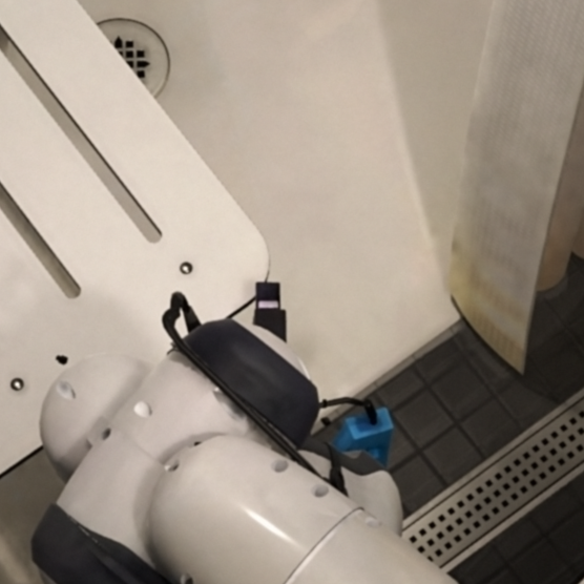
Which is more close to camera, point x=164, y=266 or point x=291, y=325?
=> point x=164, y=266
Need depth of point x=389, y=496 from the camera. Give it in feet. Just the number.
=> 6.7
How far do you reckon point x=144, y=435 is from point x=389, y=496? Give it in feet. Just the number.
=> 1.4
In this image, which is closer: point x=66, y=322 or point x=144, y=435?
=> point x=144, y=435
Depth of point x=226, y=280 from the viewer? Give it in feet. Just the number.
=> 7.7
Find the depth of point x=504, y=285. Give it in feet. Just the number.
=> 8.6
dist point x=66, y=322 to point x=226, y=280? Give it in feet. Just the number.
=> 0.5
